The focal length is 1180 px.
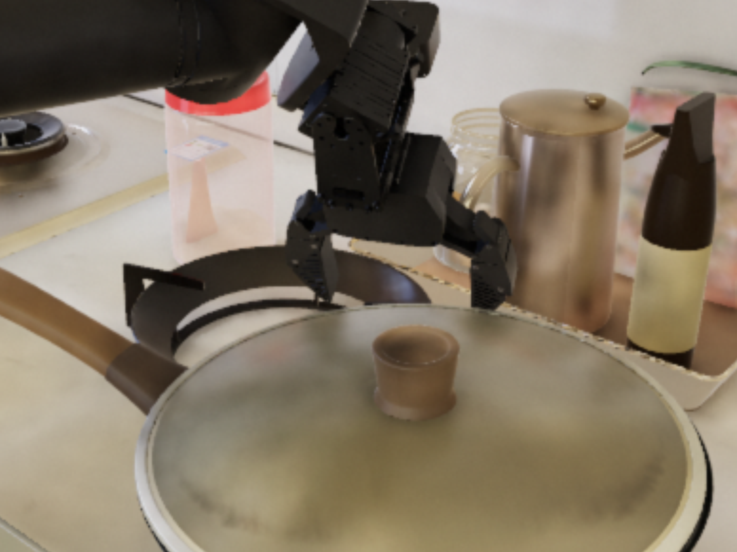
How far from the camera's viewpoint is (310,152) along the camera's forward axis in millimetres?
1380

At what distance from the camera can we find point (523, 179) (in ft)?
3.135

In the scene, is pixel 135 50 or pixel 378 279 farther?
pixel 378 279

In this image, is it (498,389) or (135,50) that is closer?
(135,50)

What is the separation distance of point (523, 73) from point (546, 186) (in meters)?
0.269

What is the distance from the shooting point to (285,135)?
1395mm

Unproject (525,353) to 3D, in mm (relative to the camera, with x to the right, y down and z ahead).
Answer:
(97, 48, 743)

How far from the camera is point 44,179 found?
4.141ft

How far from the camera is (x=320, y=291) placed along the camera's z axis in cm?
89.9

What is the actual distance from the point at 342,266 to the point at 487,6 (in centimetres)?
32.6

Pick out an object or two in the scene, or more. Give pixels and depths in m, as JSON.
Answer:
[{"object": "dark bottle", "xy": [661, 323], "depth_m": 0.931}, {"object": "red lidded plastic jar", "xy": [238, 164], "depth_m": 1.059}, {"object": "black pot support", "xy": [147, 325], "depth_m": 0.947}, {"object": "wok lid", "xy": [449, 539], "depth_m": 0.591}]

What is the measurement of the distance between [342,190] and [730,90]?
1.529ft

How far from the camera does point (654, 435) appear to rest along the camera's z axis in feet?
2.235

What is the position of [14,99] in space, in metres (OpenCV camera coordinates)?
(-0.178, -0.089, 0.589)

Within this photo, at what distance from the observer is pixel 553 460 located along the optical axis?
0.641 m

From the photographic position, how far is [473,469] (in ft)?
2.063

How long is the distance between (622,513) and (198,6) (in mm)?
348

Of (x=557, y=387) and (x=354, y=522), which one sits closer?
(x=354, y=522)
